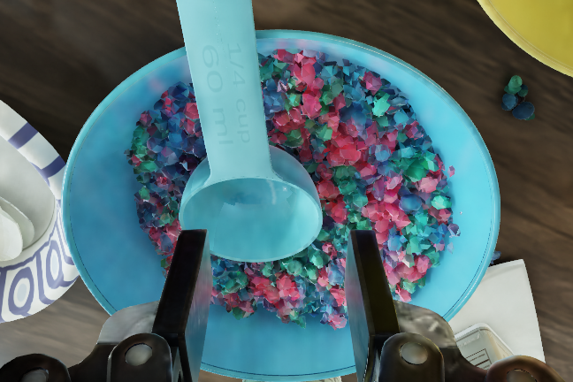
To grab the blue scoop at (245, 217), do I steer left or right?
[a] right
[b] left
[b]
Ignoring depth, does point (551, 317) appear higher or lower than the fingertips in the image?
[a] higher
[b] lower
[b]
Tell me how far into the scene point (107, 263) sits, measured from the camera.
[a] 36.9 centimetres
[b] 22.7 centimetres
[b]
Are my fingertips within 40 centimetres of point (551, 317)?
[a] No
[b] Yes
[b]
